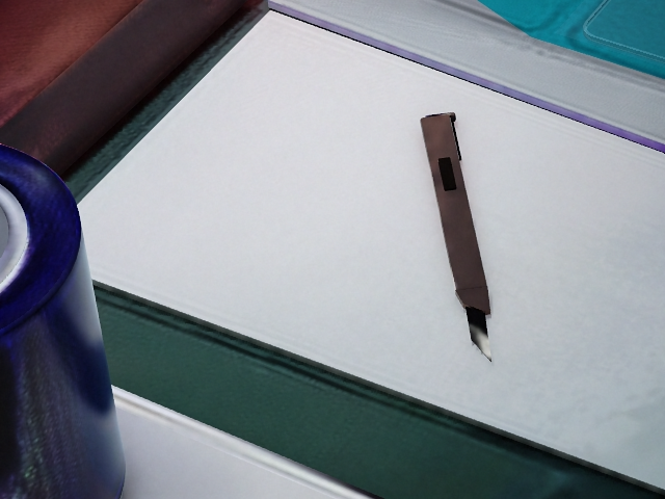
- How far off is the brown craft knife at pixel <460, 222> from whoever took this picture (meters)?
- 1.14 m.
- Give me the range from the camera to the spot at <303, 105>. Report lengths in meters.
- 1.22 m.
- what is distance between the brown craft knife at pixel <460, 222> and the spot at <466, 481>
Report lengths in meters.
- 0.15 m.
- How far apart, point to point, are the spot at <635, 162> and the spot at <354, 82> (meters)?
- 0.15 m.
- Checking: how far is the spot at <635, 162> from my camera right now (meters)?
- 1.17 m.
